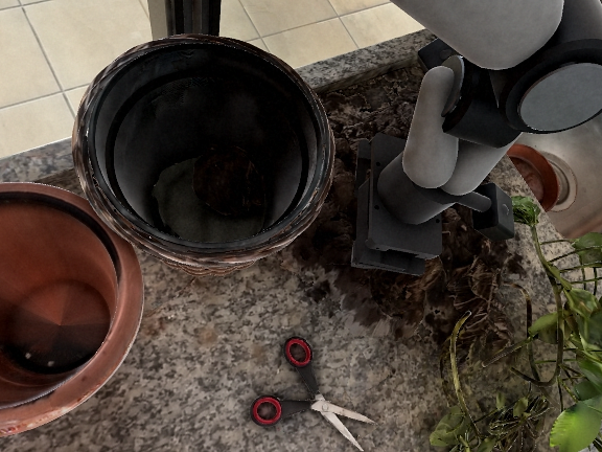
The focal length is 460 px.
* **point-to-point distance the point at (363, 141)–the brown wicker pot at pixel (170, 90):** 18 centimetres
* **the point at (124, 308) depth (from camera):** 34 centimetres
* **distance camera to the brown wicker pot at pixel (170, 90):** 43 centimetres
* **true distance the point at (101, 114) to the point at (242, 415):** 31 centimetres
* **z offset the point at (252, 430) from the point at (101, 114):** 9 centimetres
* **the point at (306, 131) z-depth:** 42 centimetres
* **depth of the point at (242, 415):** 47 centimetres
